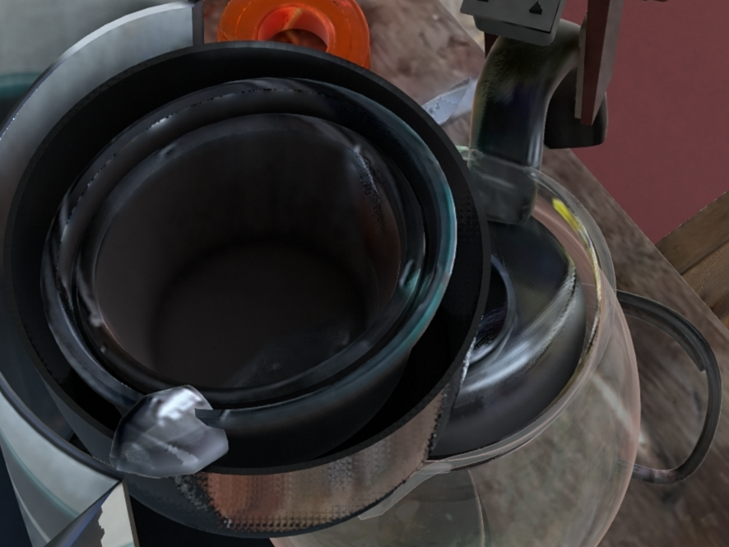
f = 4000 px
Range to the black filter basket seen at (244, 303) in inches? 44 inches
what is distance of the point at (433, 412) to the camera
I need it in inches. 42 inches
Checking: how far is the point at (328, 224) from my camera right now in inches? 44 inches
I'm wondering how far the point at (487, 64) is from the black filter basket seen at (244, 303). I need it in inches. 5 inches
Find the depth of the point at (25, 311). I need it in inches. 43 inches
Depth check: is the point at (520, 111) in front of the point at (579, 8) from the camera's point of view? Return a boolean. true
Give the depth of the point at (487, 64) relative to the camera. I need it in inches. 47 inches
